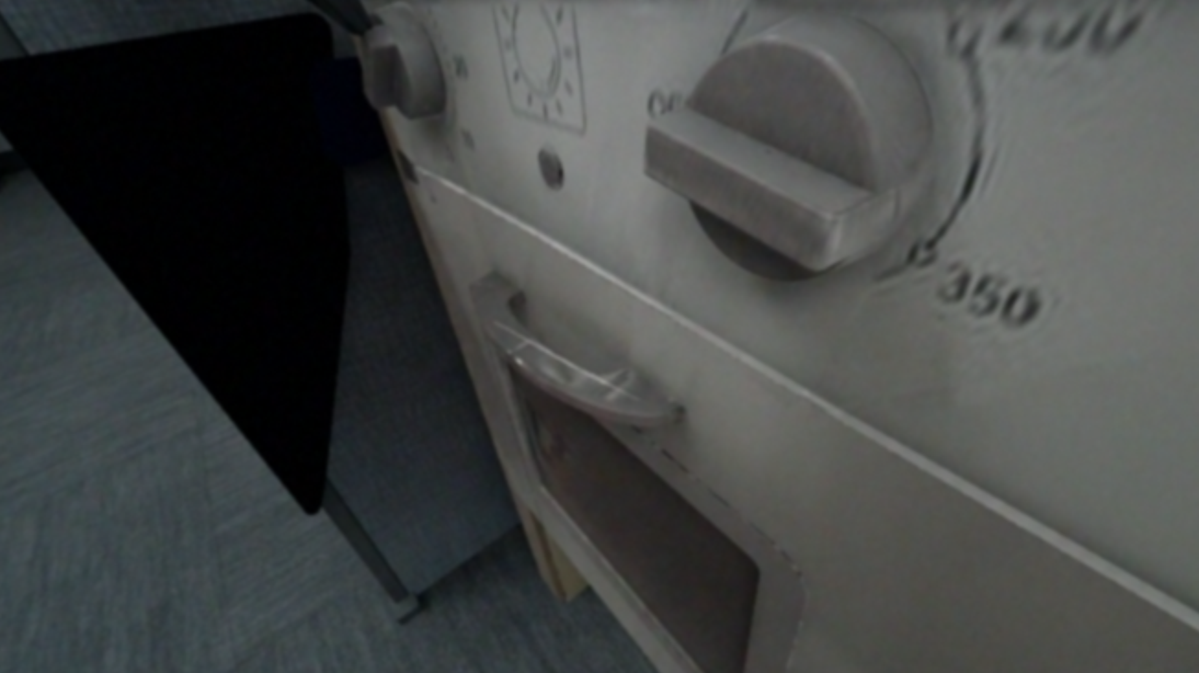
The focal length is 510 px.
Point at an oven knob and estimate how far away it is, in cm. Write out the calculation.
Location: (760, 140)
Edges: (722, 55), (891, 240)
Size in pixels = √((891 - 722)² + (240 - 55)²) = 251 px
True size ≈ 4.0 cm
Distance = focal length × true size / size in pixels = 510 × 4.0 / 251 = 8.1 cm
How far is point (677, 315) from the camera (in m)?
0.145
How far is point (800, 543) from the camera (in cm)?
14.3
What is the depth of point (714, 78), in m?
0.084
